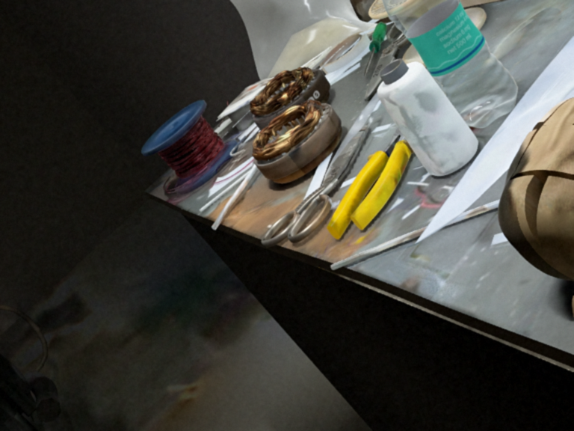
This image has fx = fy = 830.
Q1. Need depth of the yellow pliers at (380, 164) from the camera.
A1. Approximately 0.974 m

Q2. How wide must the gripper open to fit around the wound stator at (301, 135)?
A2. Approximately 0.133 m

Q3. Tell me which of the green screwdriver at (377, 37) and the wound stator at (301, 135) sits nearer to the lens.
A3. The wound stator

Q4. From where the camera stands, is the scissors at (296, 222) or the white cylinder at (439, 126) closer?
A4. The white cylinder

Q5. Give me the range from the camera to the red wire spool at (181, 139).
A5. Approximately 1.403 m

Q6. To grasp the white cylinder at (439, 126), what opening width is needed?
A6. Approximately 0.058 m

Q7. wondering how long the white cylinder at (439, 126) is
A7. Approximately 0.130 m

